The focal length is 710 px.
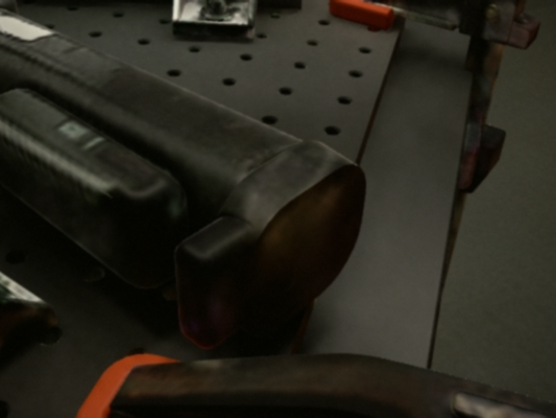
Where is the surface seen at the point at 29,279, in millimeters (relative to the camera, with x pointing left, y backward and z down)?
(73, -205, 21)

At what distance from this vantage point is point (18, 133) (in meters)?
0.191

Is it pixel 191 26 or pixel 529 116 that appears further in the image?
pixel 529 116

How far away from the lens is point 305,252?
17.9cm

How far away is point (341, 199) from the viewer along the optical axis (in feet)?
0.596

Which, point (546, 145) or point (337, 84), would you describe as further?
point (546, 145)

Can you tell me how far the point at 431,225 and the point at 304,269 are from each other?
0.280 feet

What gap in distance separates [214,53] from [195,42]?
15 millimetres

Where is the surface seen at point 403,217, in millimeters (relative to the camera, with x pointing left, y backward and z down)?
(-45, -255, 3)

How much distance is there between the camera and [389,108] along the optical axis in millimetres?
318

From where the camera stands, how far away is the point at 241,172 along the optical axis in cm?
17.4

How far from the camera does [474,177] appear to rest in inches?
14.45

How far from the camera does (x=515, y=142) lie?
1.711 metres

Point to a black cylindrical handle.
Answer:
[275,193]

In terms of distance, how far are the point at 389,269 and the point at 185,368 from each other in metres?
0.095

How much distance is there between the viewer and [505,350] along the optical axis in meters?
1.192

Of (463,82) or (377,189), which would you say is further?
(463,82)

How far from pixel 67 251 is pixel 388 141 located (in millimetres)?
143
